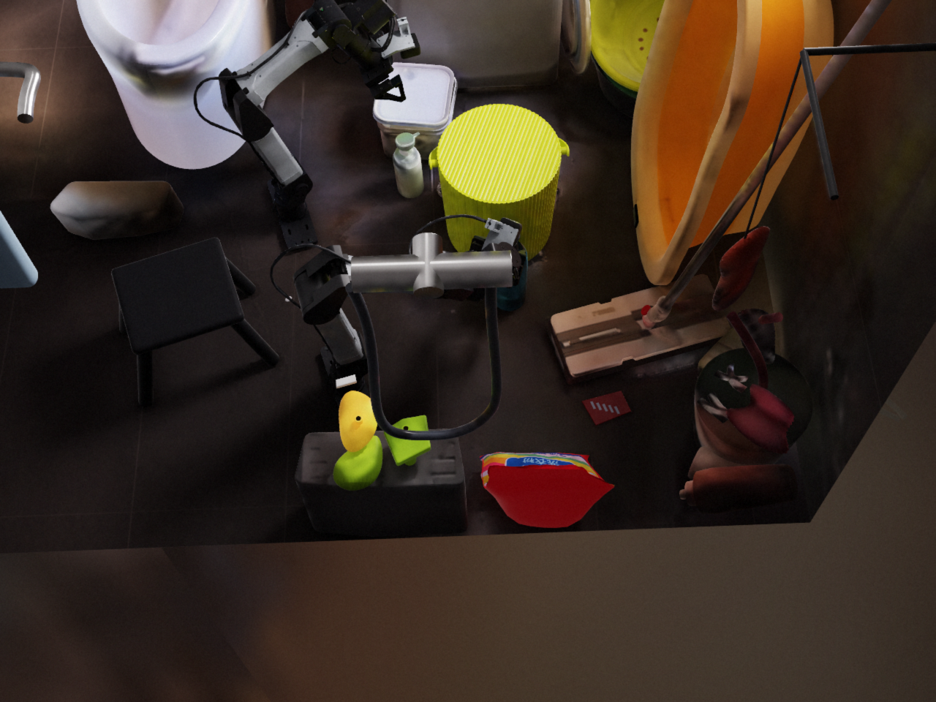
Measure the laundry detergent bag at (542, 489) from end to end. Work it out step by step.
Real size ~ 22.5 cm
Opposite edges: (487, 489), (609, 489)
Size in the image = 609 - 487 = 122 px
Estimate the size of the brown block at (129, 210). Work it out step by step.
Real size ~ 28.2 cm
Opposite edges: (51, 210), (183, 210)
Size in the image = 183 - 51 = 132 px
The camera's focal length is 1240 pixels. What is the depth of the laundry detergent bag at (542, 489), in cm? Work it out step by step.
Distance from the camera = focal length * real size / size in the image = 1240 * 22.5 / 122 = 228.7 cm
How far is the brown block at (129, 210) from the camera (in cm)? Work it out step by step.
Distance from the camera = focal length * real size / size in the image = 1240 * 28.2 / 132 = 264.9 cm
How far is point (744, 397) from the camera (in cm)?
235.4
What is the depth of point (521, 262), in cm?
243.0
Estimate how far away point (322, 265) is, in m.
2.201
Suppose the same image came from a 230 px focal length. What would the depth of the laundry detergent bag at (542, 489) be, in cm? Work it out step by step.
Distance from the camera = focal length * real size / size in the image = 230 * 22.5 / 122 = 42.4 cm
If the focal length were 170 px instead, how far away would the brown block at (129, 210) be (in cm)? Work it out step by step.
Distance from the camera = focal length * real size / size in the image = 170 * 28.2 / 132 = 36.3 cm
